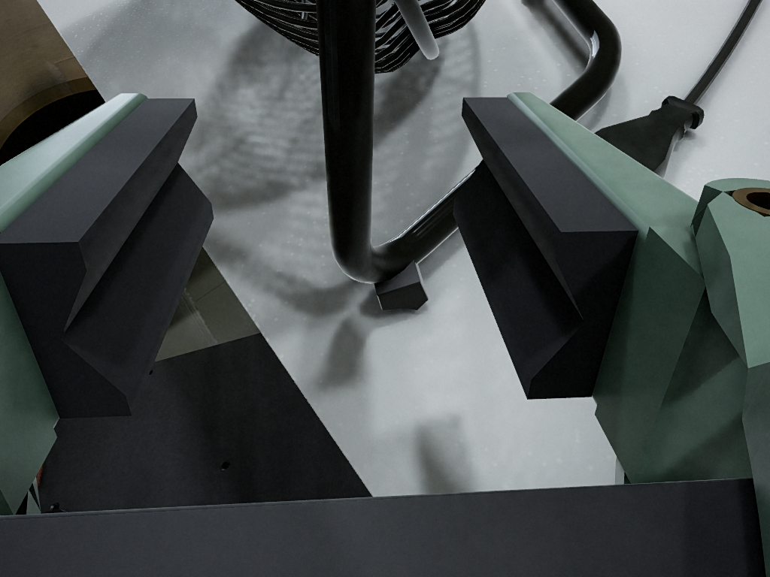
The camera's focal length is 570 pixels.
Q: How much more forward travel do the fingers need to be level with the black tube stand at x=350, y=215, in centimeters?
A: Around 3.3 centimeters to go.
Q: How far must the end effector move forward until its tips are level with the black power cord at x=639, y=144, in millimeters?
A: The black power cord at x=639, y=144: 80 millimeters.
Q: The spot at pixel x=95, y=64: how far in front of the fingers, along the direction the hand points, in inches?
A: Roughly 10.7 inches.
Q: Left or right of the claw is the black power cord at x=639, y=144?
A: Right, that's it.
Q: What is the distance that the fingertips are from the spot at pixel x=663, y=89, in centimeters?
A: Approximately 17.3 centimeters.
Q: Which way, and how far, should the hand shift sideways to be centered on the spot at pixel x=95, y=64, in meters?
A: Looks like 0.144 meters left.
